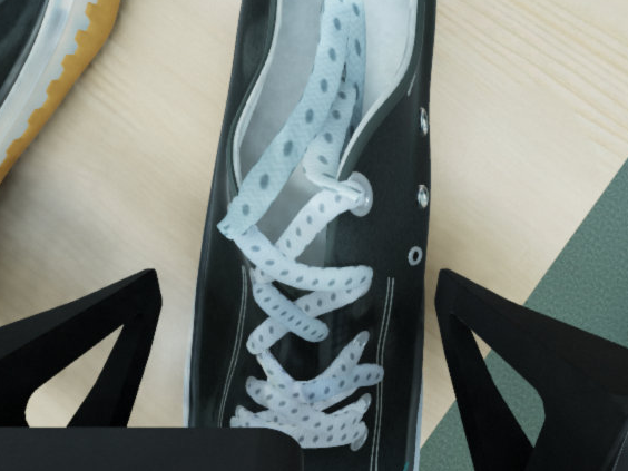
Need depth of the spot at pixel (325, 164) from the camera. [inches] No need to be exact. Estimated at 4 in.
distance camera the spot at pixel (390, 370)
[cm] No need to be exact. Roughly 14 cm from the viewpoint.
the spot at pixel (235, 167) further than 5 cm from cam Yes.
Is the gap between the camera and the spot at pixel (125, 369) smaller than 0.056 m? No.
